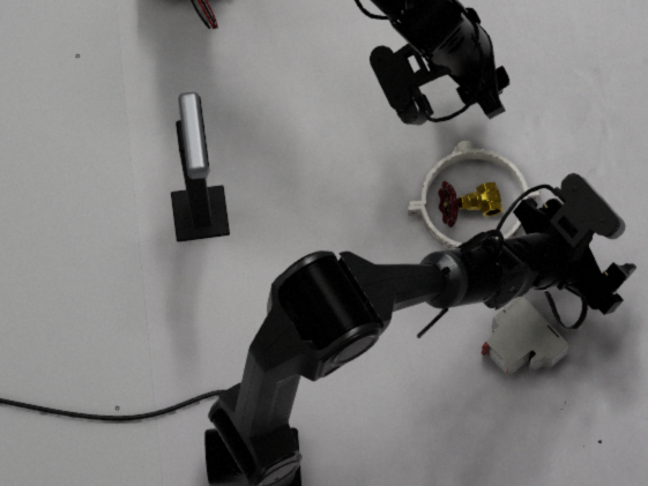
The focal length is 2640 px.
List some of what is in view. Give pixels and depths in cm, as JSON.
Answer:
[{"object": "white pipe clamp", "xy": [463, 150], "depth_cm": 294.9}, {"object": "brass valve", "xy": [488, 195], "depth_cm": 292.6}, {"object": "circuit breaker", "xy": [528, 338], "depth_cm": 285.9}]

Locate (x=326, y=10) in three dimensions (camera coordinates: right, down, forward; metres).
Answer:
(0.003, -0.267, 3.031)

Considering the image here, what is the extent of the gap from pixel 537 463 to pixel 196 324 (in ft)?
1.32

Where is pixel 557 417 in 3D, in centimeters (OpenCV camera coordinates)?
(25.3, 19.0, 286.5)

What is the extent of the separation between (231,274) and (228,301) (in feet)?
0.11

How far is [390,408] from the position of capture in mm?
2872

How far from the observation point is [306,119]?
9.798 ft

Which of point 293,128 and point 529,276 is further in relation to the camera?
point 293,128

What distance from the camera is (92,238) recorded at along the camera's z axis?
2.94 meters

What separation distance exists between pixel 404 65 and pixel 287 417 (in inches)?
15.85

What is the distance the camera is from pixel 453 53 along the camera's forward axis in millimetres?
2706

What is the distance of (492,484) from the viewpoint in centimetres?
284.2

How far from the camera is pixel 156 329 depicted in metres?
2.91

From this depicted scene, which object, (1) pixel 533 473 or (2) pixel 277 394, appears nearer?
(2) pixel 277 394

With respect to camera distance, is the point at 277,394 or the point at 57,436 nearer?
the point at 277,394

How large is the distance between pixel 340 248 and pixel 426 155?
14.8cm

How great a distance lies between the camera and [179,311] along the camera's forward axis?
2.91 m

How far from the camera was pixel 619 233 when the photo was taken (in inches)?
107.74
